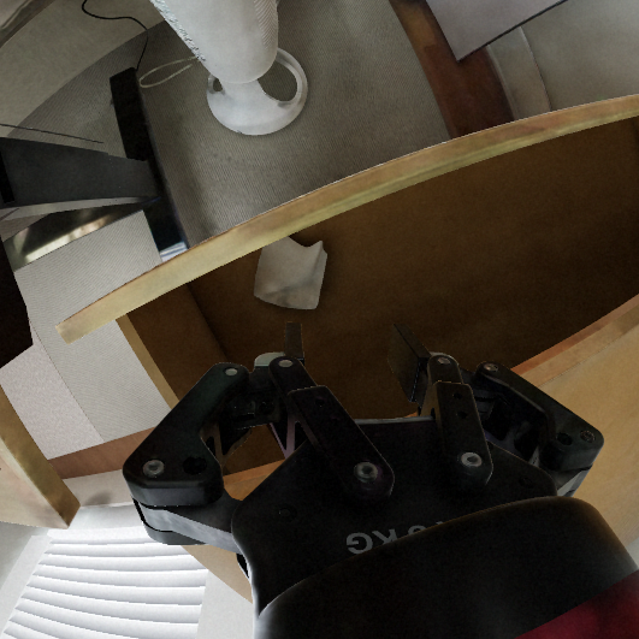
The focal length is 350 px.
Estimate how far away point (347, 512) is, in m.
0.065
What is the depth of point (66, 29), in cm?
42.2
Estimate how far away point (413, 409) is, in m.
0.452
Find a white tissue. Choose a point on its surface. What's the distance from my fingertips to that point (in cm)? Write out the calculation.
Where the fingertips would meet: pixel (345, 339), depth ≈ 16.9 cm
White tissue: pixel (299, 276), depth ≈ 36.1 cm
Ahead = object depth - fingertip depth = 36.1 - 16.9 = 19.2 cm
Right of the fingertips ≈ -2.0 cm
Down from the fingertips ≈ -5.1 cm
Total distance = sqrt(ahead^2 + right^2 + down^2) = sqrt(19.2^2 + (-2.0)^2 + (-5.1)^2) = 20.0 cm
